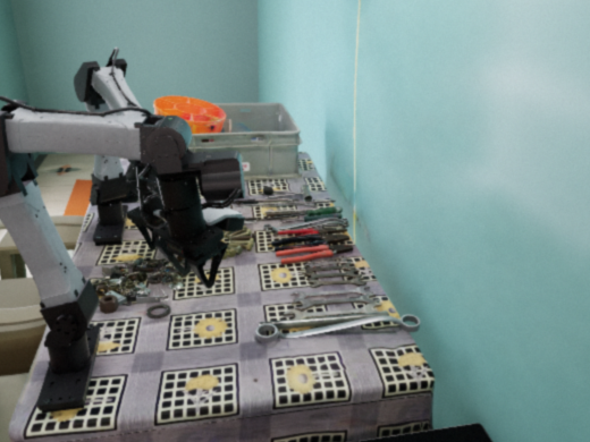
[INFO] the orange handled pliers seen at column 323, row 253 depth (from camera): 1.36 m
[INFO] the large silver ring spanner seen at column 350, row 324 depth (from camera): 1.09 m
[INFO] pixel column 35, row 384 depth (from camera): 0.95 m
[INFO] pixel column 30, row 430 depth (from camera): 0.86 m
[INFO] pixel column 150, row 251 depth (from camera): 1.39 m
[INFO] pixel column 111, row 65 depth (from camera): 1.28 m
